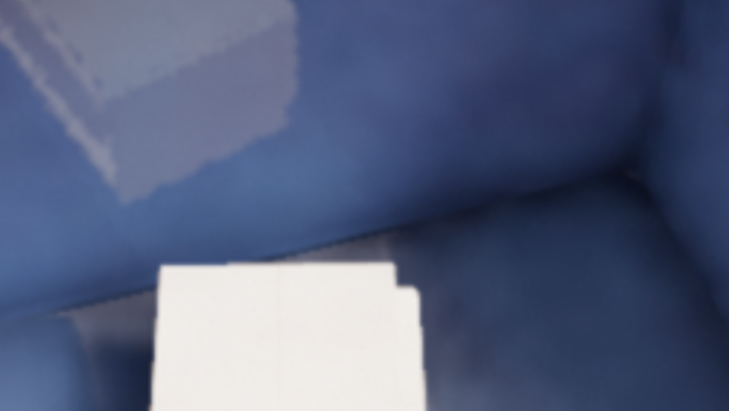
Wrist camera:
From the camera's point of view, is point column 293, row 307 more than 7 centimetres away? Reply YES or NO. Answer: YES.
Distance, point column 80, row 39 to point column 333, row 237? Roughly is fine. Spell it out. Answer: Four centimetres.
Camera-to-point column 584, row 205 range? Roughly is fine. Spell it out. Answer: Fifteen centimetres.
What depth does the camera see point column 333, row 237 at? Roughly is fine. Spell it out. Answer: Fourteen centimetres.
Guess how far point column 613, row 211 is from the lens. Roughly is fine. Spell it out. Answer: Fifteen centimetres.
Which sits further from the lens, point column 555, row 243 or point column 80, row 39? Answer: Point column 555, row 243.
